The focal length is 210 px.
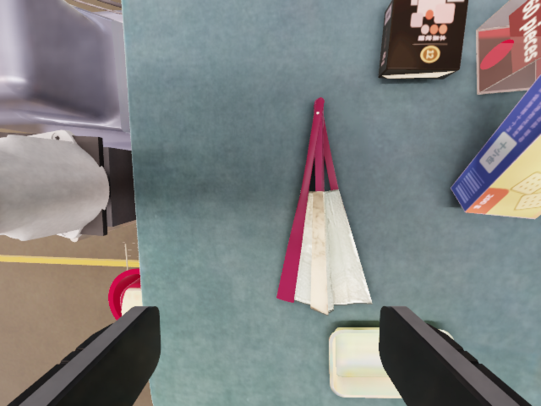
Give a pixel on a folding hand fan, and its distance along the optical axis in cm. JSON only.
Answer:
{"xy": [320, 222], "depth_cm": 31.6}

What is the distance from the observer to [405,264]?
34.3 centimetres

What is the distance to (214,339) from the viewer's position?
39.1cm

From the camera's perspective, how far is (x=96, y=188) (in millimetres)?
348

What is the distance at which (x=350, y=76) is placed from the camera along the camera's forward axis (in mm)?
313

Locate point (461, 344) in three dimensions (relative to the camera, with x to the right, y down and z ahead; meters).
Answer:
(0.320, 0.238, 0.354)

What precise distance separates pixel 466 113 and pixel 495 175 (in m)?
0.114

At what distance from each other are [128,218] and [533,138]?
0.591 metres

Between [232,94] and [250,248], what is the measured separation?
0.251 m

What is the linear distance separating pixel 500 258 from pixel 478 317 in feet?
0.340

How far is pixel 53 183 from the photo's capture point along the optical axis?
29.2 cm

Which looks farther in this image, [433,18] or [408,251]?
[408,251]

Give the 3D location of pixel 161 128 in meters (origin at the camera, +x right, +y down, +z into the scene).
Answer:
(-0.178, -0.123, 0.346)

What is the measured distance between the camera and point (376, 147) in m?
0.323

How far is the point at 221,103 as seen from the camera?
333 mm

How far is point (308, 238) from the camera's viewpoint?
332 millimetres

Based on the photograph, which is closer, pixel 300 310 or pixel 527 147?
pixel 527 147

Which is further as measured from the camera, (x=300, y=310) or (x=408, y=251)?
(x=300, y=310)
